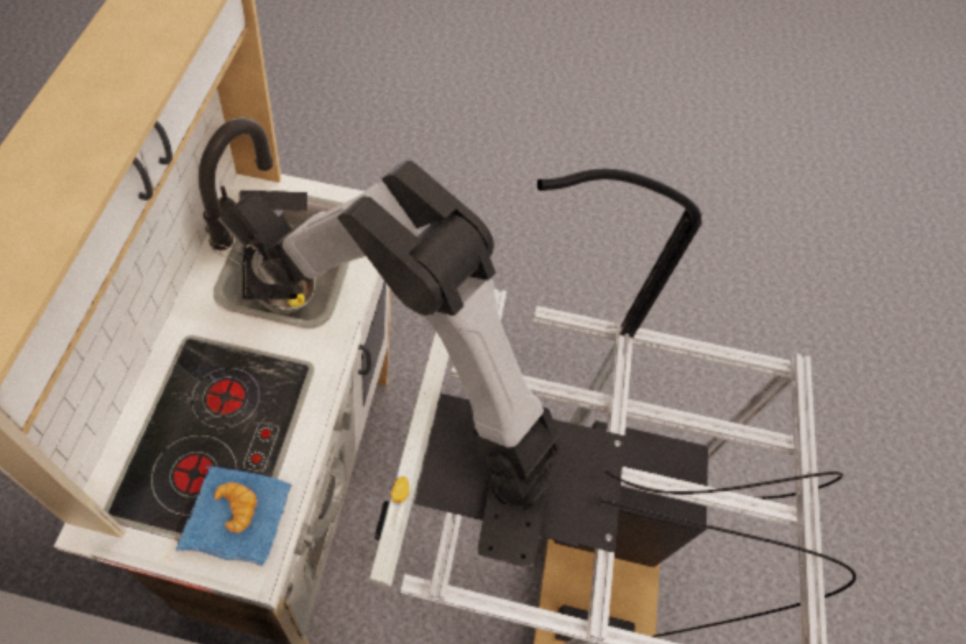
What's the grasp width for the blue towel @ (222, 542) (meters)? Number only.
0.108
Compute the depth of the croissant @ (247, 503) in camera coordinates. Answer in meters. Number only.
0.894
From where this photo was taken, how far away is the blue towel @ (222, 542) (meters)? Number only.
0.886
